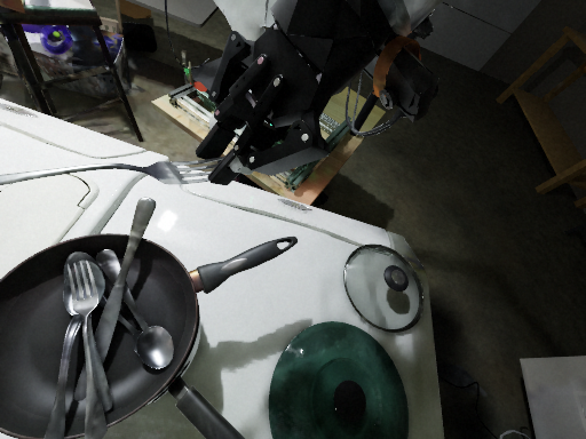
In the real scene, the glass lid at (x=371, y=281) and the spoon at (x=158, y=341) are separated by 38.6cm, point to point.
The glass lid at (x=371, y=281) has a depth from the camera of 51.9cm.
From the look of it, the stool at (x=42, y=97) is 123.7cm from the camera.
In this image, the depth of the black pot at (x=189, y=396) is roughly 28.3cm.
The camera sees the spoon at (x=158, y=341) at a depth of 30.6cm.
The camera is separated from pixel (x=187, y=159) by 170.3cm.
